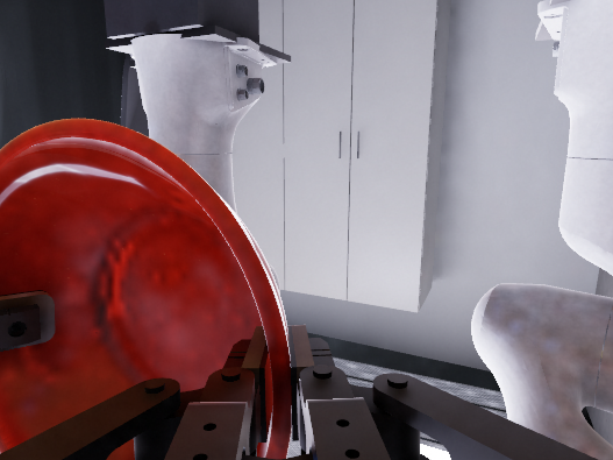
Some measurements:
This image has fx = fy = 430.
Question: Where along the depth axis is the surface at (x=206, y=170), counting from the camera?
a. 167mm
b. 551mm
c. 370mm
d. 248mm
Answer: b. 551mm

Question: Depth to the surface at (x=4, y=306), please.
a. 104mm
b. 170mm
Answer: b. 170mm

Question: camera to the surface at (x=94, y=184) distance pls
a. 182mm
b. 84mm
c. 396mm
Answer: a. 182mm

Question: Can you tell me whether the surface at (x=122, y=440) or the surface at (x=555, y=35) is closer to the camera?
a. the surface at (x=122, y=440)
b. the surface at (x=555, y=35)
Answer: a. the surface at (x=122, y=440)

Question: distance from the surface at (x=206, y=170) to the surface at (x=122, y=440)?
a. 486mm
b. 221mm
Answer: a. 486mm

Question: What depth does the camera see the surface at (x=87, y=332) at?
a. 600mm
b. 214mm
c. 128mm
d. 358mm
Answer: b. 214mm

Question: Let me know the depth of the surface at (x=98, y=186).
a. 40mm
b. 85mm
c. 184mm
d. 394mm
Answer: c. 184mm

